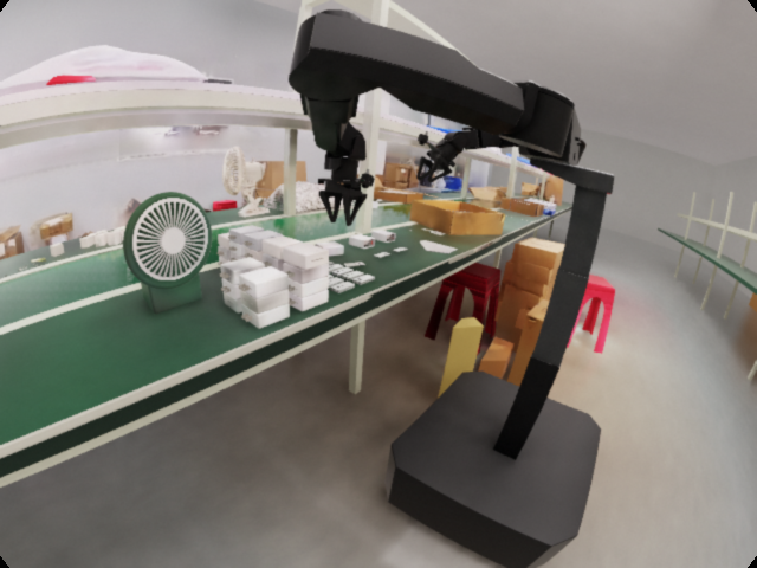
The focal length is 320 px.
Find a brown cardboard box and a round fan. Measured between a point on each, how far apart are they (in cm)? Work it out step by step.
Brown cardboard box: pixel (483, 224), depth ≈ 130.0 cm
Round fan: pixel (162, 257), depth ≈ 46.0 cm
Gap across the image ≈ 83.8 cm
Depth gap = 130.0 - 46.0 = 84.0 cm
Total distance = √(gap across the image² + depth gap²) = √(83.8² + 84.0²) = 118.7 cm
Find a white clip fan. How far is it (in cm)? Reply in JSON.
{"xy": [256, 170], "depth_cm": 128.7}
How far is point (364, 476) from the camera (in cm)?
99.3
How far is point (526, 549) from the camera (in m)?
0.564
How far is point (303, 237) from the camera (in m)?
1.047
